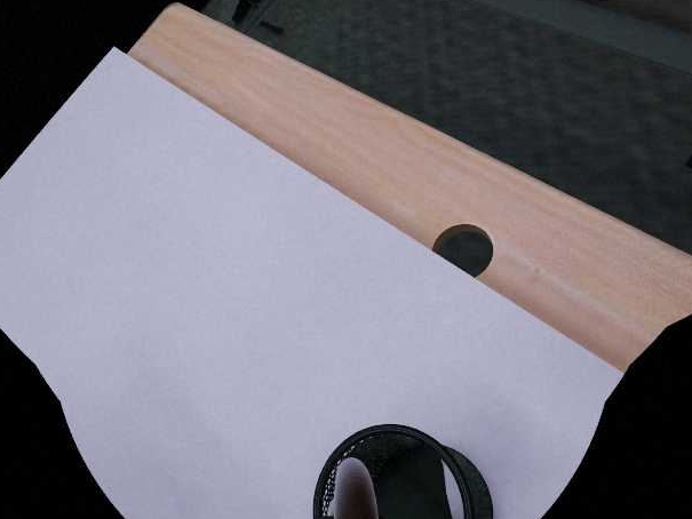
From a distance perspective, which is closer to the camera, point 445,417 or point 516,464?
point 516,464

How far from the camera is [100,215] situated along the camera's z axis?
623mm

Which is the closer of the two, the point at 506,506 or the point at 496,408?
the point at 506,506

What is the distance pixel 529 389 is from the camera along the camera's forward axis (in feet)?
1.276

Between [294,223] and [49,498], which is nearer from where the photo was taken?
[49,498]

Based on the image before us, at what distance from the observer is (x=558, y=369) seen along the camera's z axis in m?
0.386

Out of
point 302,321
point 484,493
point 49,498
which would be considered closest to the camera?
point 49,498

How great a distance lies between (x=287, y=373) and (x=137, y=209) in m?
0.269

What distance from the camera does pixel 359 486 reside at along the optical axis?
0.344 feet

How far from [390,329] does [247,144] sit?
25.8 centimetres

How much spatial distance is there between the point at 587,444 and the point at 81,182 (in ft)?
1.922

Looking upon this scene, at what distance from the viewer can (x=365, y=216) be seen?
0.491 meters

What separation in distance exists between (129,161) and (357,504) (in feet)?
2.009

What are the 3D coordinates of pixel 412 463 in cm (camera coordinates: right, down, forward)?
(4.7, 14.4, 40.1)

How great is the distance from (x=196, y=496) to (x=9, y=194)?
1.547 feet

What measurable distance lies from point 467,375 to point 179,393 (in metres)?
0.255

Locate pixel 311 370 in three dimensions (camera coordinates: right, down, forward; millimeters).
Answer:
(-28, 90, 458)

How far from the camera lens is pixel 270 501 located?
43.1 cm

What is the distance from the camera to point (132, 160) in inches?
25.05

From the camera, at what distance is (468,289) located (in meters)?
0.431

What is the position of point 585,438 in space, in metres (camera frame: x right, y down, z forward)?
(0.153, 0.114, 0.365)

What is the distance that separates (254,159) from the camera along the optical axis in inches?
22.33

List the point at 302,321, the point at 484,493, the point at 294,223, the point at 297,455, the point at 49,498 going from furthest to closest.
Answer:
the point at 294,223
the point at 302,321
the point at 297,455
the point at 484,493
the point at 49,498
